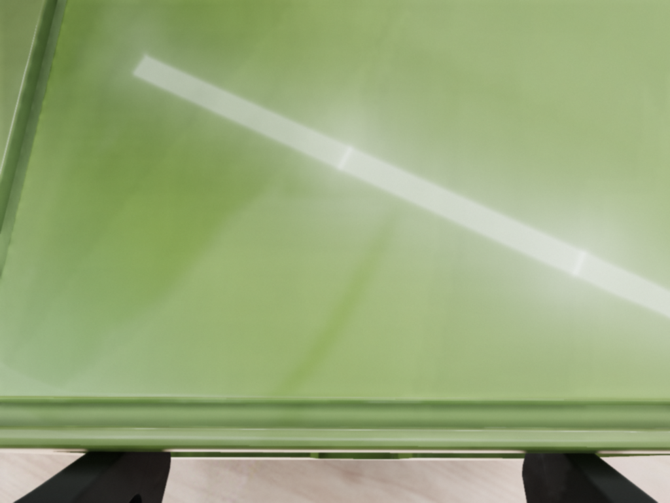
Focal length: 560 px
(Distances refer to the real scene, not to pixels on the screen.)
> How far is the point at (x=563, y=31) from the point at (x=434, y=221)?
4.4 cm
> Give me the direct distance from the point at (x=403, y=372) to the point at (x=631, y=242).
4.0 cm
> What distance separates the point at (x=631, y=242) from the camera?
8.5 cm
> Quick one: the point at (x=403, y=372) or the point at (x=563, y=31), which is farther out from the camera?
the point at (x=563, y=31)
> What's the range from the camera to the point at (x=401, y=407)?
7.9 cm
> So is the point at (x=77, y=213) further from the camera than 19 cm, would you say? Write 1 for yes and 0 for no.
0
> What's the camera's distance to the point at (x=434, y=221)?
8.6 cm
